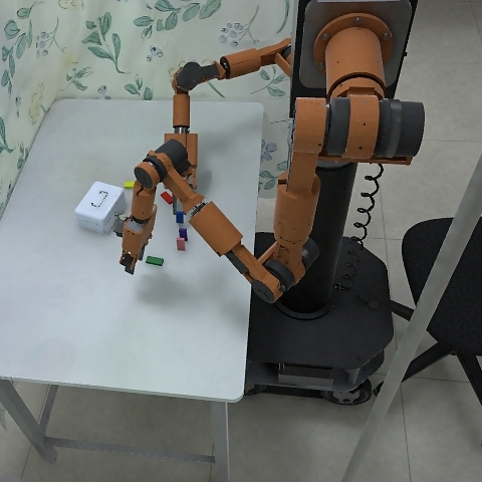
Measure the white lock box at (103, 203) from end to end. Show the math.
True size ≈ 13.3 cm
Opposite edges: (86, 227), (116, 186)
Apparent size = sqrt((116 - 86)^2 + (227 - 186)^2) = 51 px
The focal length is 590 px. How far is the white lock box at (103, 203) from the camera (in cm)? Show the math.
Distance from the camera = focal length * true size / apparent size = 590 * 13.3 / 51 = 153.9 cm
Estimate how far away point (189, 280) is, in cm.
141.3
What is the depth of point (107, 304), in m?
1.391
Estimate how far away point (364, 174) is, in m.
2.592
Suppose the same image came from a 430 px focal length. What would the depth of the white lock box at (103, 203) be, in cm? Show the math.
Distance from the camera = focal length * true size / apparent size = 430 * 13.3 / 51 = 112.1 cm
